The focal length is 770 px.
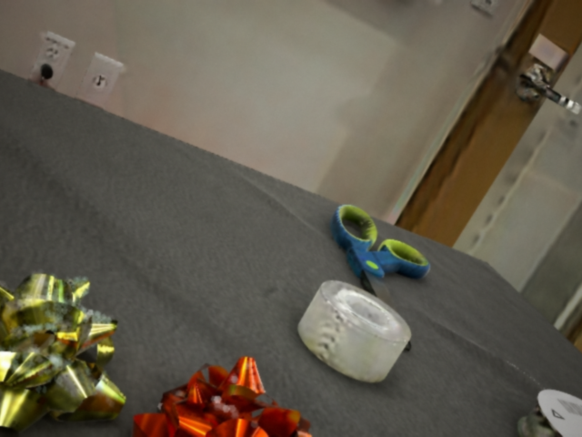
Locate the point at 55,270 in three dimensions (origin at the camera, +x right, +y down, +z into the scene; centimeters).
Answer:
(-10.4, 2.3, 34.0)

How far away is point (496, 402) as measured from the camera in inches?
17.95

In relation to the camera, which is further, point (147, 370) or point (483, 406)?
point (483, 406)

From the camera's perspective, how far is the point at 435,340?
0.499m

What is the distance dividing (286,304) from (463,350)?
5.63 inches

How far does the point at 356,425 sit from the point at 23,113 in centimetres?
29.9

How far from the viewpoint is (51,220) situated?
1.255ft

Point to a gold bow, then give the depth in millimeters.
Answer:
(26,341), 239 millimeters

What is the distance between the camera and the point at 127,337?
321mm

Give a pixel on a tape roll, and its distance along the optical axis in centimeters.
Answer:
(338, 339), 38.5 centimeters

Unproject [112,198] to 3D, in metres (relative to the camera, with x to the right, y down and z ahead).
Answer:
(-0.102, -0.012, 0.441)

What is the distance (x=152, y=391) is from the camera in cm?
29.5

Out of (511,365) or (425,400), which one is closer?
(425,400)

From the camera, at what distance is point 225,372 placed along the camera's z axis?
28.4cm

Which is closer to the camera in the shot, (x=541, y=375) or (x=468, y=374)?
(x=468, y=374)

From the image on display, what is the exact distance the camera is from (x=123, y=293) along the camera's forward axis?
0.353 meters

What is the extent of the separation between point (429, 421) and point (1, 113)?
0.312m

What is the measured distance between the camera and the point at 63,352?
0.252m

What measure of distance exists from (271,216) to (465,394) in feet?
0.634
